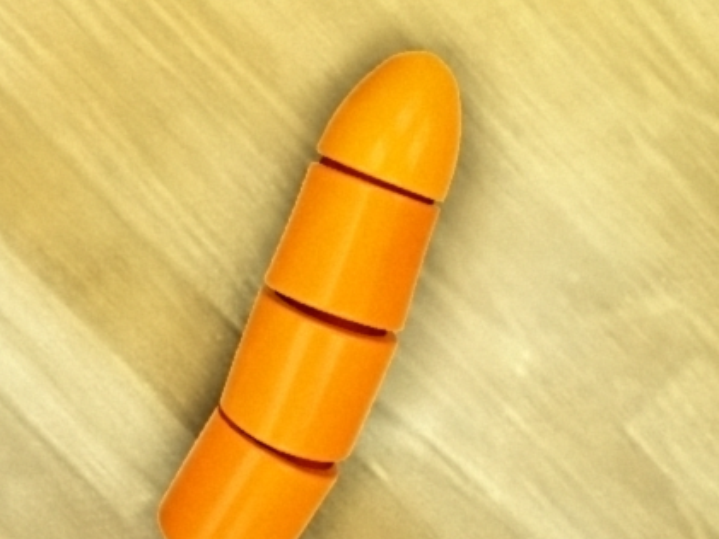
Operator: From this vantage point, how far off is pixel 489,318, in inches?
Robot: about 12.9in
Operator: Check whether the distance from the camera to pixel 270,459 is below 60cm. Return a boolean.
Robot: true
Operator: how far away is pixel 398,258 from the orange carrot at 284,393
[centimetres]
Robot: about 4.0cm
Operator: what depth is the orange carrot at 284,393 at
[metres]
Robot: about 0.294m
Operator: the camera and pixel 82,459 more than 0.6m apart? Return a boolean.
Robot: false
